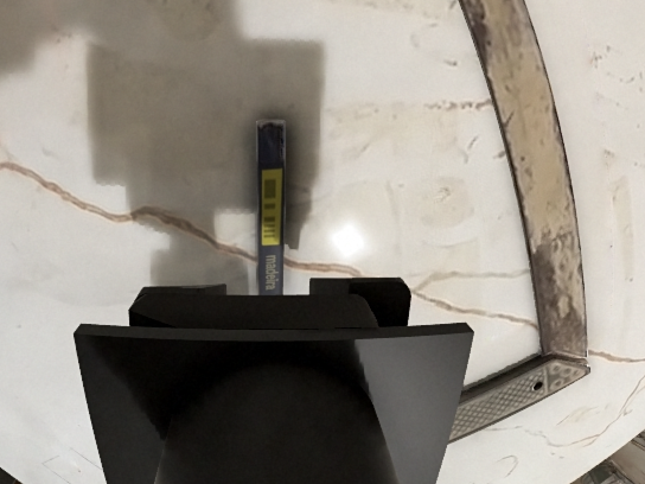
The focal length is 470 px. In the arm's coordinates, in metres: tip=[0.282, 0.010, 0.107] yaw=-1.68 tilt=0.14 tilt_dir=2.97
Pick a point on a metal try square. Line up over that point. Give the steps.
Metal try square: at (551, 274)
Spot straight below the gripper: (267, 272)
Error right in the picture ≈ 0.173 m
Error up in the picture ≈ -0.008 m
Picture right, in the arm's axes = (cos(yaw), sin(yaw)) = (cos(-1.68), sin(-1.68)) = (-0.109, -0.994)
Picture up, in the arm's axes = (-sin(yaw), cos(yaw)) = (0.994, -0.109)
Move = error right × picture right + error up × picture up = 0.173 × (-0.109, -0.994) + (-0.008) × (0.994, -0.109) = (-0.027, -0.171) m
Target = tip + move = (0.282, 0.010) + (-0.027, -0.171) = (0.255, -0.161) m
Length of the move = √((-0.027)² + (-0.171)²) = 0.173 m
Lined up before moving (within 0.02 m)? 0.173 ≥ 0.02, so no
